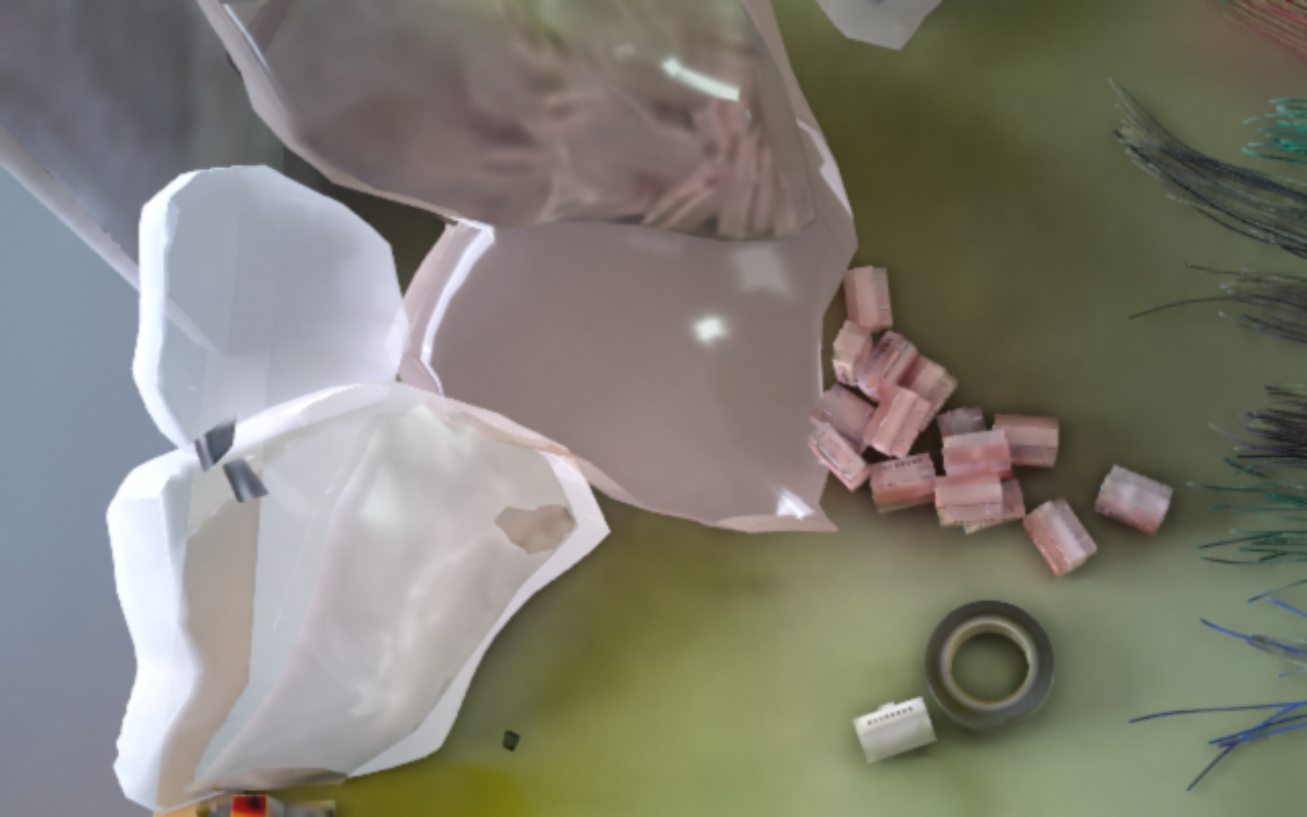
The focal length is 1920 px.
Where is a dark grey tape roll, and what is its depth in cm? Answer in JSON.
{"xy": [940, 681], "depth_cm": 89.0}
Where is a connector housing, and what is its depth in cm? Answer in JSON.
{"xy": [989, 456], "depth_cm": 91.5}
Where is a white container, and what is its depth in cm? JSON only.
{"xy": [272, 370], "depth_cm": 94.0}
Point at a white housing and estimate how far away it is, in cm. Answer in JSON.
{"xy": [907, 734], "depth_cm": 88.6}
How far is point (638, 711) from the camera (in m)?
0.929
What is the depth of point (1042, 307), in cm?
96.5
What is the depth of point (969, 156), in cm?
100.3
